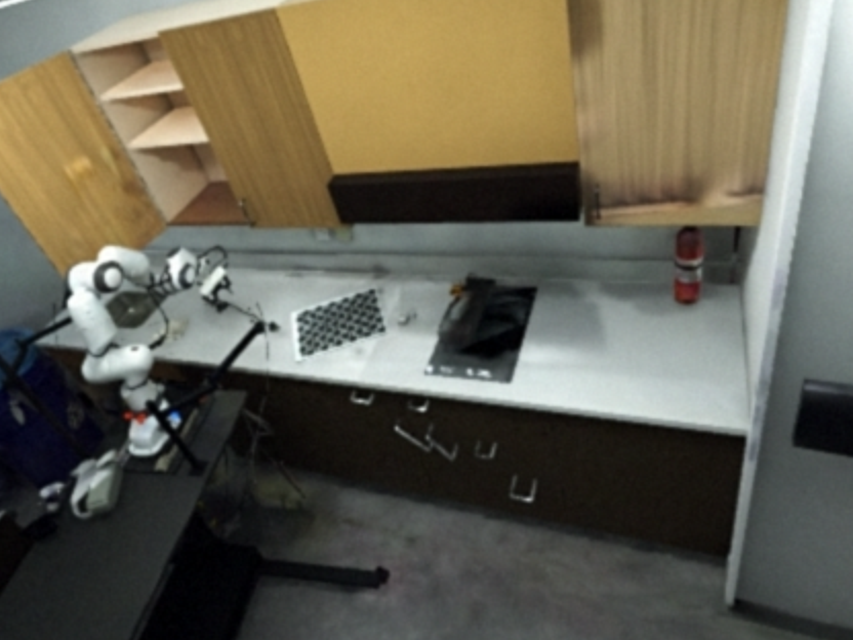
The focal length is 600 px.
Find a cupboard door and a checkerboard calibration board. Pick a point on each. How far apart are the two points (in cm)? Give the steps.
Cupboard door: at (277, 152), depth ≈ 203.0 cm
Checkerboard calibration board: at (355, 312), depth ≈ 252.3 cm
Gap across the image ≈ 62.2 cm
Depth gap = 252.3 - 203.0 = 49.3 cm
Straight-line distance = sqrt(gap across the image^2 + depth gap^2) = sqrt(62.2^2 + 49.3^2) = 79.4 cm
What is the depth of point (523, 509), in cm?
242.8
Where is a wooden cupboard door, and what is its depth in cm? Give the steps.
Position in the image: (50, 150)
Edge pixels: (4, 200), (114, 137)
Apparent size = sqrt((114 - 4)^2 + (200 - 137)^2) = 127 px
True size ≈ 44.9 cm
Depth = focal length * true size / apparent size = 600 * 44.9 / 127 = 212.1 cm
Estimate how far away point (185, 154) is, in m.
2.606
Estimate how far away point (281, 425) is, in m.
2.723
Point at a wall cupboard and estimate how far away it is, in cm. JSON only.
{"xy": [128, 83], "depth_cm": 225.8}
